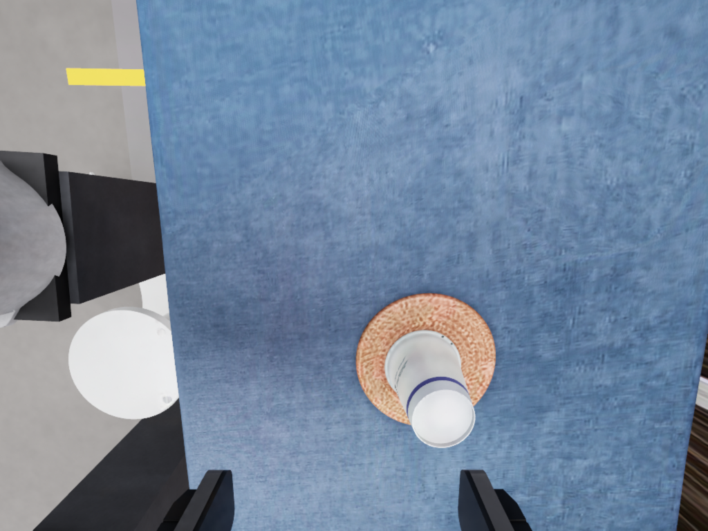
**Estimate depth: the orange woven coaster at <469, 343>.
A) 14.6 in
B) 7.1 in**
A) 14.6 in

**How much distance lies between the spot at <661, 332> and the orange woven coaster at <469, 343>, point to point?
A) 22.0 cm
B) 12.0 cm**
A) 22.0 cm

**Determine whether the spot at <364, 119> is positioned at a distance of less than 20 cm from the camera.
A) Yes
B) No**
B) No

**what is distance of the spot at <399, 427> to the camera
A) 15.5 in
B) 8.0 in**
A) 15.5 in

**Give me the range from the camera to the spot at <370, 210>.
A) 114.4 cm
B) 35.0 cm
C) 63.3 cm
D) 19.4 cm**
B) 35.0 cm

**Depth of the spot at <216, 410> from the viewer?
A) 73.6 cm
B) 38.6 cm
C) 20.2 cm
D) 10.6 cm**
B) 38.6 cm

